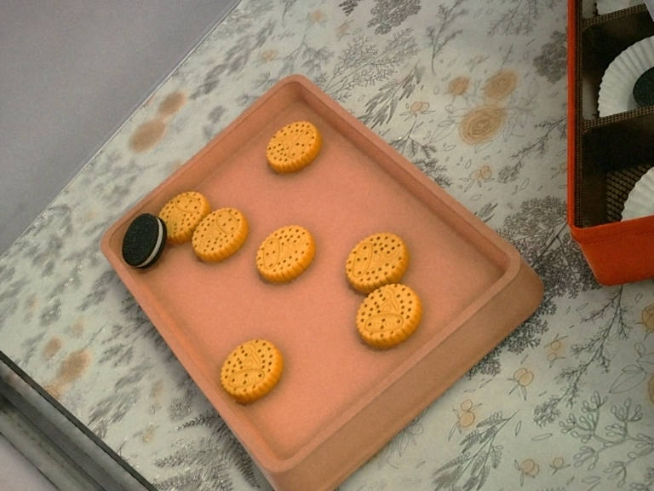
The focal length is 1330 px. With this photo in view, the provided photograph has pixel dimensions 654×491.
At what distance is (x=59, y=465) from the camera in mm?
1122

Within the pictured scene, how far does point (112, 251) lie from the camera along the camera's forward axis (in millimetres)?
1116

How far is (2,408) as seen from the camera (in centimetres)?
121.4

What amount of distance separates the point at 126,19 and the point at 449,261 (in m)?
0.49

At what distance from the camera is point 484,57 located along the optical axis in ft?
3.62

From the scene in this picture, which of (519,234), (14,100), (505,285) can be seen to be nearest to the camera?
(505,285)

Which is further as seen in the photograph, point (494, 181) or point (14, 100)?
point (14, 100)

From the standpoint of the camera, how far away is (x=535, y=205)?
98.1 cm

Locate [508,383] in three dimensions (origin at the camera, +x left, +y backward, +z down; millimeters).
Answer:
(-122, -896, 93)

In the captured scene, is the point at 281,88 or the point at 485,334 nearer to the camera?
the point at 485,334

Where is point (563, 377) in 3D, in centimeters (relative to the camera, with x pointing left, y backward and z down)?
(-15.6, -87.9, 8.7)

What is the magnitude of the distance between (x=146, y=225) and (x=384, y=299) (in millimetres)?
253

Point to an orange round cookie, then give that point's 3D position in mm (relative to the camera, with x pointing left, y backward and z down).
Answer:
(370, 256), at (-32, -984, 8)

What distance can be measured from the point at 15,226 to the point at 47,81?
14.5 centimetres

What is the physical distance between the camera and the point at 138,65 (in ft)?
4.32

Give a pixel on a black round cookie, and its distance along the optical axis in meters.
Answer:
(152,239), 1.096 meters

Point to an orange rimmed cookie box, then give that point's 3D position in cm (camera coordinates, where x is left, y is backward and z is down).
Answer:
[626,259], at (-19.8, -88.0, 0.9)

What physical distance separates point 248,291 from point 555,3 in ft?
1.15

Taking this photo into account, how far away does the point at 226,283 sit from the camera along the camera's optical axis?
3.470 feet

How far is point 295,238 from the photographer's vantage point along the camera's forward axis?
1.03 meters
